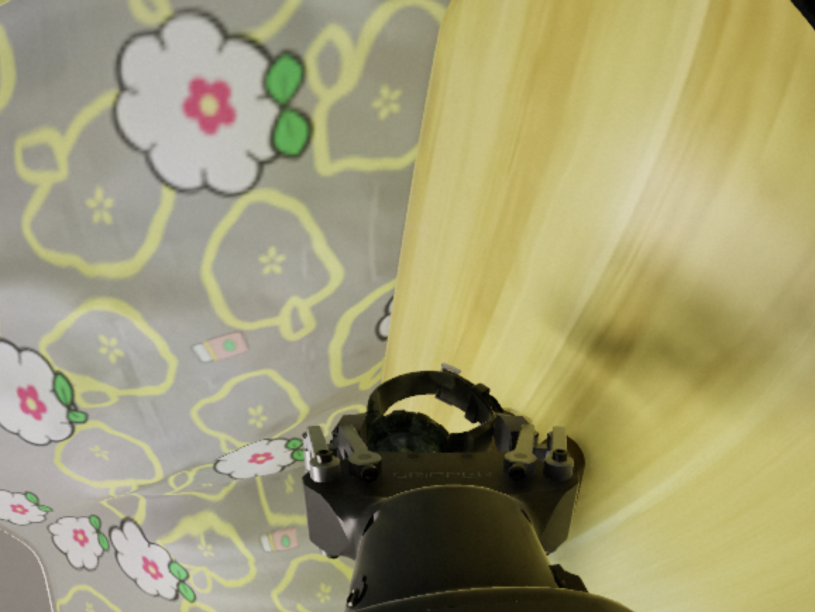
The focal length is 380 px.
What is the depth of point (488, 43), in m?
0.25
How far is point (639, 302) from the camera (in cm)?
21.9
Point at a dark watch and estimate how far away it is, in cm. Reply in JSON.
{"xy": [408, 427], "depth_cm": 17.8}
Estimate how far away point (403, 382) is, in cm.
23.6
